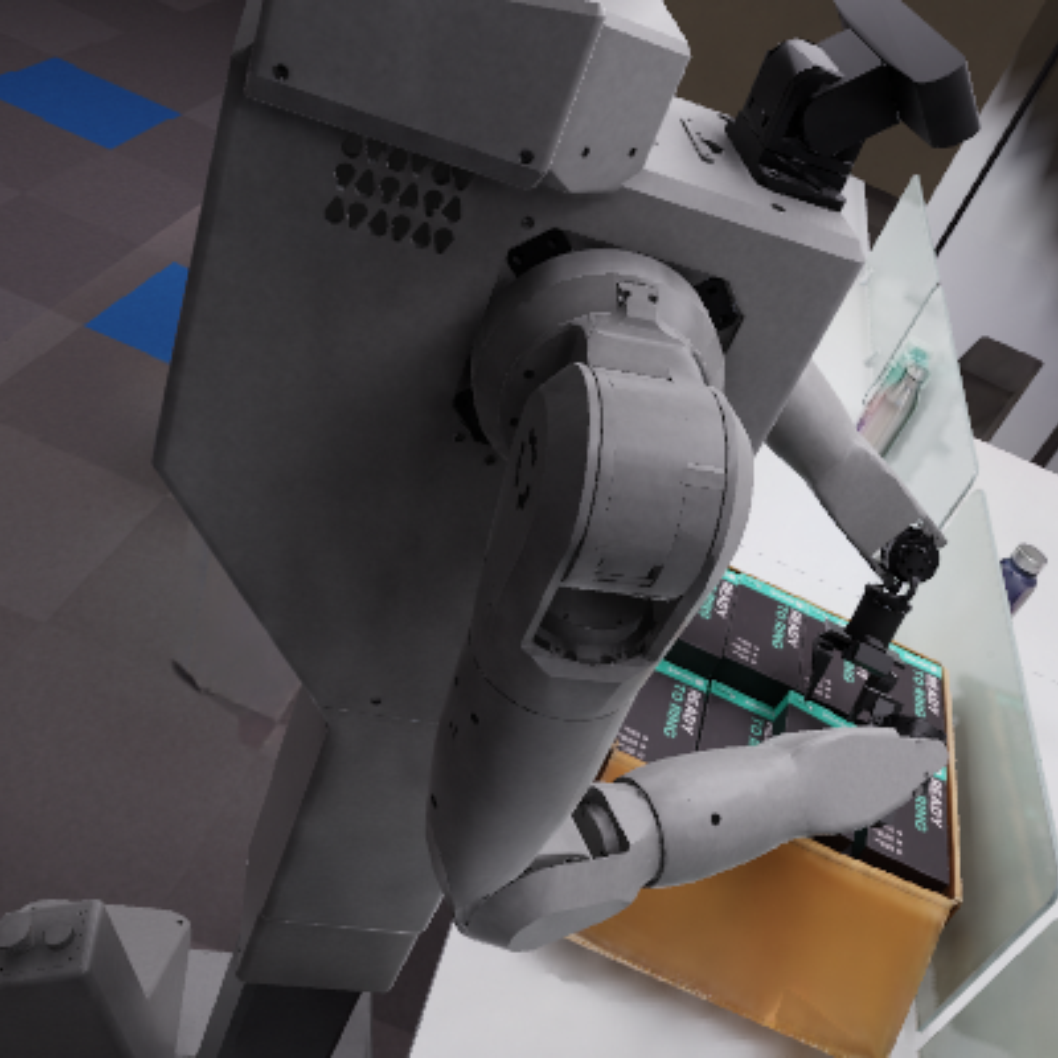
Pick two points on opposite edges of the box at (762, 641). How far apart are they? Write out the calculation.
Real size: about 10.8 cm
Edges: (727, 631), (801, 652)
Size in pixels = sqrt((801 - 727)^2 + (652 - 631)^2) = 77 px
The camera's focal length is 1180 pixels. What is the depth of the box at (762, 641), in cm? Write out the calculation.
Depth = focal length * real size / size in pixels = 1180 * 10.8 / 77 = 165.5 cm
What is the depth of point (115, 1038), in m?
1.259
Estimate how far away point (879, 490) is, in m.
1.381
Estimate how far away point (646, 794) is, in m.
0.979
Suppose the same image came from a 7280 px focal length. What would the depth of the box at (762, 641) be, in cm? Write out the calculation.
Depth = focal length * real size / size in pixels = 7280 * 10.8 / 77 = 1021.1 cm
